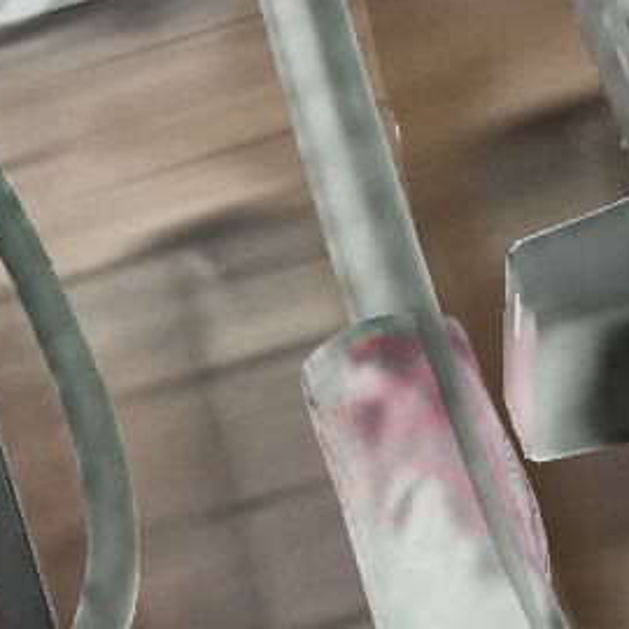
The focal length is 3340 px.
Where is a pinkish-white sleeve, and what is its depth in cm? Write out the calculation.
Location: (420, 490)
Edge pixels: (342, 513), (465, 467)
Apparent size = √((465 - 342)² + (513 - 467)²) = 131 px
Actual size ≈ 1.9 cm
Depth = focal length · actual size / apparent size = 3340 · 1.9 / 131 = 48.4 cm
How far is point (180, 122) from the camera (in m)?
1.368
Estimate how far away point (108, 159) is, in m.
1.364
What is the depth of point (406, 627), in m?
0.454
